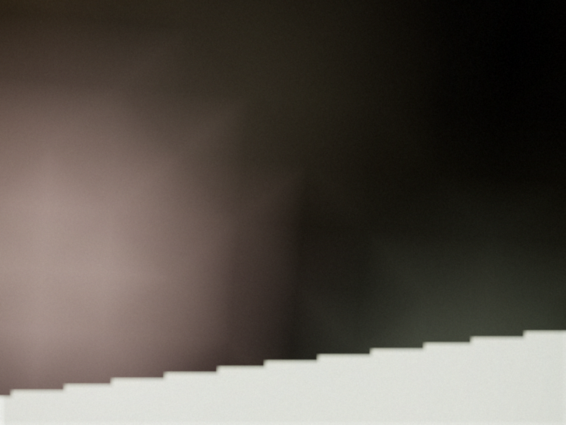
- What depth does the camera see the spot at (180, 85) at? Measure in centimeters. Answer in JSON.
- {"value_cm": 48.1}
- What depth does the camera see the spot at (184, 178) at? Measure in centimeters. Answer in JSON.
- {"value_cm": 48.7}
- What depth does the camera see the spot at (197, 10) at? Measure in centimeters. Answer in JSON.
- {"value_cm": 47.8}
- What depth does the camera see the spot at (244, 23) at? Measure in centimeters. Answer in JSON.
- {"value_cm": 47.9}
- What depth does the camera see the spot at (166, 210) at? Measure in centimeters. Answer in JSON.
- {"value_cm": 48.8}
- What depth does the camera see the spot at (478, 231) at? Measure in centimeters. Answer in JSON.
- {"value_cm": 49.5}
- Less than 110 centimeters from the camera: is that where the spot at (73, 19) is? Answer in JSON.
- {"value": true}
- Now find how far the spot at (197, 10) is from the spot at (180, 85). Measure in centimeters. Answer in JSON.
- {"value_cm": 2.2}
